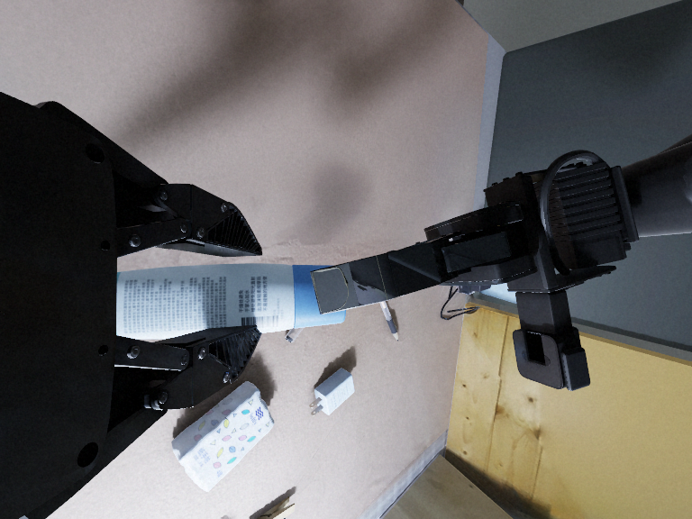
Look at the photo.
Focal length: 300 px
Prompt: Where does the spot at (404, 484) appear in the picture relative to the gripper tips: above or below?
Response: Below

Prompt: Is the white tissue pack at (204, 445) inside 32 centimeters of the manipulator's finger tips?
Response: Yep

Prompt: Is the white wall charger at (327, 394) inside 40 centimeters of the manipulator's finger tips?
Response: Yep

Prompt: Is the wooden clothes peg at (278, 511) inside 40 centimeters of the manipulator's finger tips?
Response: Yep

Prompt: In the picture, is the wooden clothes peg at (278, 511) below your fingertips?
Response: Yep

